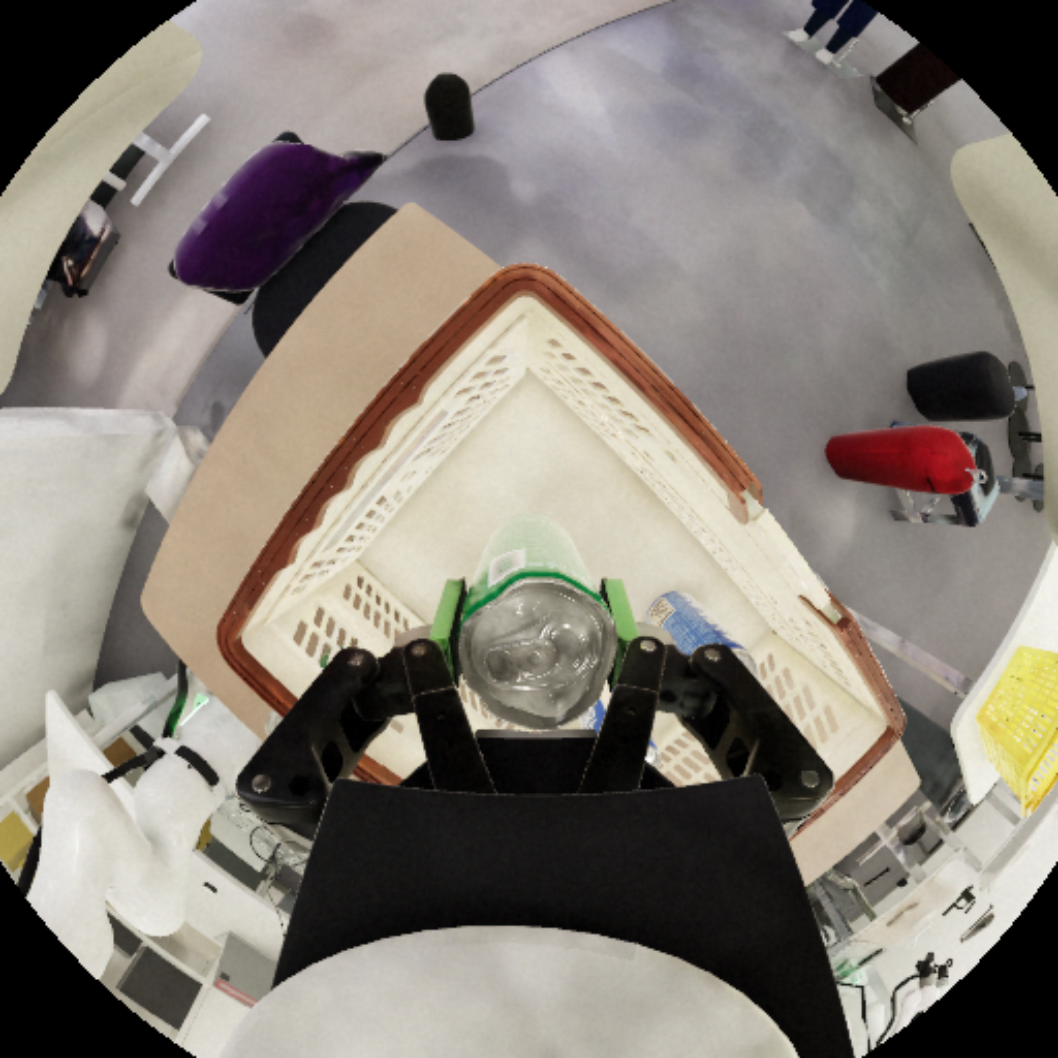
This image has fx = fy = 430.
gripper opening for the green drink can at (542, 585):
5.1cm
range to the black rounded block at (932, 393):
102.7cm
